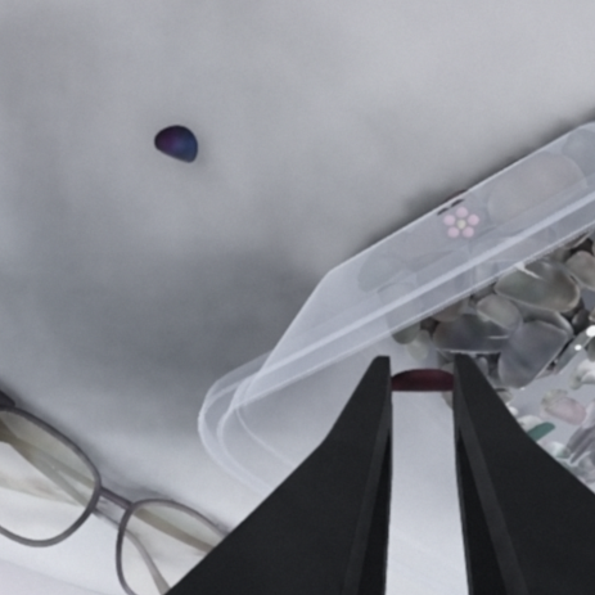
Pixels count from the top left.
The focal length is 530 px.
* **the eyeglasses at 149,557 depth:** 214mm
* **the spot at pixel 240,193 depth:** 126mm
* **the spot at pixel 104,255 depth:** 147mm
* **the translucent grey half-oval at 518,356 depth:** 128mm
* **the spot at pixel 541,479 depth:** 59mm
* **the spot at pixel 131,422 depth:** 197mm
